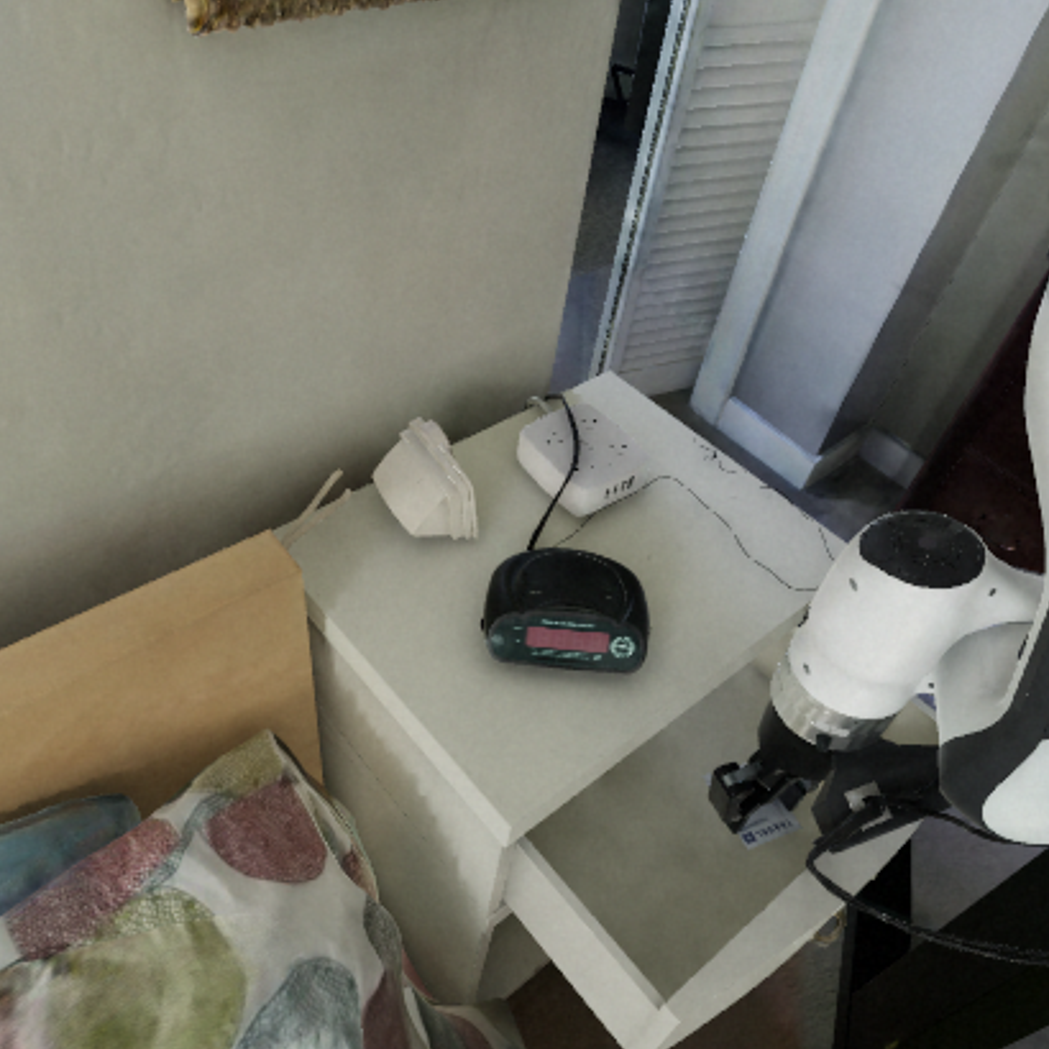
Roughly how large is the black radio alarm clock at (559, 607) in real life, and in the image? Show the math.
True size ≈ 13.8 cm
Endpoints: (483, 601), (649, 615)
Size in the image = √((649 − 483)² + (615 − 601)²) = 167 px
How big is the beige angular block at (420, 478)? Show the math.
True size ≈ 10.6 cm
Endpoints: (399, 440), (453, 539)
Size in the image = √((453 − 399)² + (539 − 440)²) = 113 px
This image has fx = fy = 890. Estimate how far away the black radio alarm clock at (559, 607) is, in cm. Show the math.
Depth = focal length × true size ÷ size in the image = 890 × 13.8 ÷ 167 = 73.5 cm
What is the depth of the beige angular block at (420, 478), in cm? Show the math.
Depth = focal length × true size ÷ size in the image = 890 × 10.6 ÷ 113 = 83.5 cm
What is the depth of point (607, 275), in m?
2.44
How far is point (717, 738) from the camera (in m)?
0.93
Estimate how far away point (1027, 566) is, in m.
1.34
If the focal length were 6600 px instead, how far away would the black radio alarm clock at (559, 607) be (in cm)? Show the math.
Depth = focal length × true size ÷ size in the image = 6600 × 13.8 ÷ 167 = 545.4 cm
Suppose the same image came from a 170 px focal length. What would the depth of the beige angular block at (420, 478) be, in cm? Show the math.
Depth = focal length × true size ÷ size in the image = 170 × 10.6 ÷ 113 = 15.9 cm
